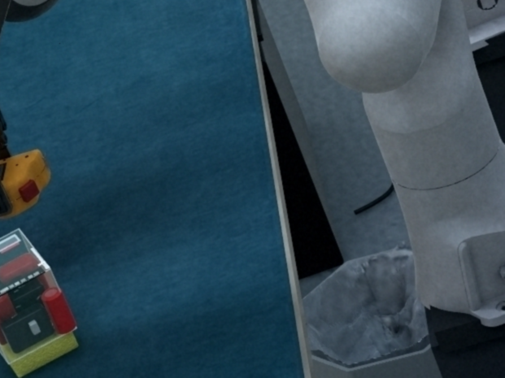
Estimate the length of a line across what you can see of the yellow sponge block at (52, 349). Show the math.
Physical size: about 7.2 cm
Edge pixels: (13, 371), (75, 338)
Size in pixels = sqrt((75 - 13)^2 + (371 - 338)^2) = 70 px
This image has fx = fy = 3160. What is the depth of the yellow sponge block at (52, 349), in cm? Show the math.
Distance from the camera = focal length * physical size / size in pixels = 3160 * 7.2 / 70 = 325.0 cm
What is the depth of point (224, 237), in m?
3.31
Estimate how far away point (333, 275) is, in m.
4.00
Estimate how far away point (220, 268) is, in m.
3.26
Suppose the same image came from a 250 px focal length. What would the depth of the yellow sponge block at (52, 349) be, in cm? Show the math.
Distance from the camera = focal length * physical size / size in pixels = 250 * 7.2 / 70 = 25.7 cm
